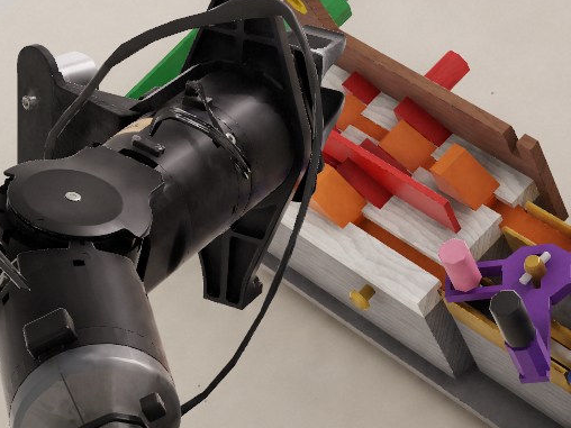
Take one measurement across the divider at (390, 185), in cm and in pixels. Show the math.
Actual size ≈ 2.7 cm
Edge pixels: (375, 206), (404, 168)
Size in pixels = √((404 − 375)² + (206 − 168)²) = 48 px
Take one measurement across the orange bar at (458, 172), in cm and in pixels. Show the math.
Actual size ≈ 2.5 cm
Edge pixels: (446, 193), (470, 153)
Size in pixels = √((470 − 446)² + (193 − 153)²) = 47 px
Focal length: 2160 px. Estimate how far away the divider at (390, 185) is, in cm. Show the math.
Depth = focal length × actual size ÷ size in pixels = 2160 × 2.7 ÷ 48 = 121.5 cm
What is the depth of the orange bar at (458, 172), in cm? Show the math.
Depth = focal length × actual size ÷ size in pixels = 2160 × 2.5 ÷ 47 = 114.9 cm
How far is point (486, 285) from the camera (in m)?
1.100
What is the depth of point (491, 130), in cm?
112.1
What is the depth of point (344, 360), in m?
1.210
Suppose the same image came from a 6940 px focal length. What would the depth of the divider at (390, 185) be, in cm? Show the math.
Depth = focal length × actual size ÷ size in pixels = 6940 × 2.7 ÷ 48 = 390.4 cm
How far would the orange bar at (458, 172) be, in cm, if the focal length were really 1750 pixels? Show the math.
Depth = focal length × actual size ÷ size in pixels = 1750 × 2.5 ÷ 47 = 93.1 cm
